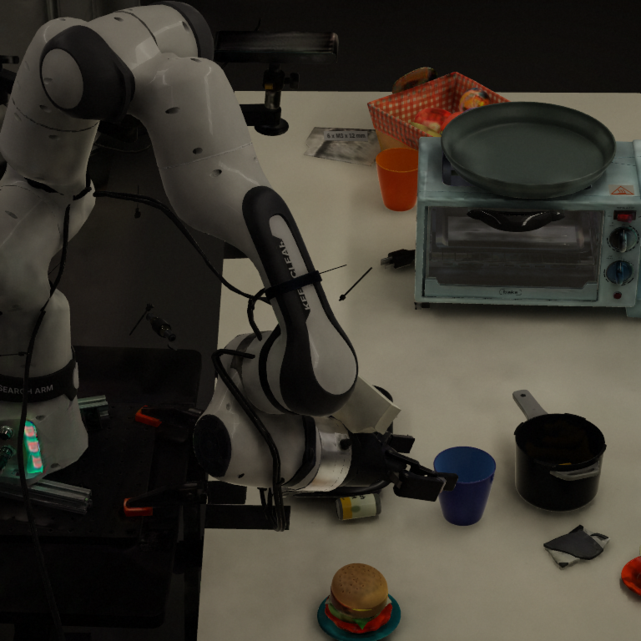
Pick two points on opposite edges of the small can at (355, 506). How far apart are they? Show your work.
True span ≈ 5.6 cm
Edges: (336, 509), (380, 503)
Span in the image = sqrt((380 - 336)^2 + (509 - 503)^2) = 44 px
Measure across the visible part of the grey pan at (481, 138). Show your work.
True span ≈ 24.5 cm
Edges: (443, 150), (615, 150)
Span in the image = 615 - 443 = 172 px
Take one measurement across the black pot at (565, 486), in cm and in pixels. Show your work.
True span ≈ 11.4 cm
Edges: (515, 451), (605, 448)
Span in the image = sqrt((605 - 515)^2 + (451 - 448)^2) = 90 px
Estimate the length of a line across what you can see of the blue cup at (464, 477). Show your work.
True span ≈ 10.1 cm
Edges: (464, 446), (464, 526)
Span in the image = 526 - 446 = 80 px
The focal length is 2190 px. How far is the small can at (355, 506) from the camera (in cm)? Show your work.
Distance from the camera = focal length * true span / span in the image = 2190 * 5.6 / 44 = 278.7 cm
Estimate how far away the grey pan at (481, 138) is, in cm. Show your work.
Distance from the camera = focal length * true span / span in the image = 2190 * 24.5 / 172 = 311.9 cm
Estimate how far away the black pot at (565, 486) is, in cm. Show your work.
Distance from the camera = focal length * true span / span in the image = 2190 * 11.4 / 90 = 277.4 cm
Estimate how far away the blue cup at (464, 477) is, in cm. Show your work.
Distance from the camera = focal length * true span / span in the image = 2190 * 10.1 / 80 = 276.5 cm
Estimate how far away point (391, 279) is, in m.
3.267
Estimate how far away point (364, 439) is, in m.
2.569
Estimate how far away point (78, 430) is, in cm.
288.3
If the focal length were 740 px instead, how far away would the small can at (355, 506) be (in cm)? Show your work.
Distance from the camera = focal length * true span / span in the image = 740 * 5.6 / 44 = 94.2 cm
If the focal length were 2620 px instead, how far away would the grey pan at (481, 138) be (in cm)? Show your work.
Distance from the camera = focal length * true span / span in the image = 2620 * 24.5 / 172 = 373.2 cm
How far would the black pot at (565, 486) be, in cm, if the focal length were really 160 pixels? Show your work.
Distance from the camera = focal length * true span / span in the image = 160 * 11.4 / 90 = 20.3 cm
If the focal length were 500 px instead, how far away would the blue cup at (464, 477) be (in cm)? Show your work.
Distance from the camera = focal length * true span / span in the image = 500 * 10.1 / 80 = 63.1 cm
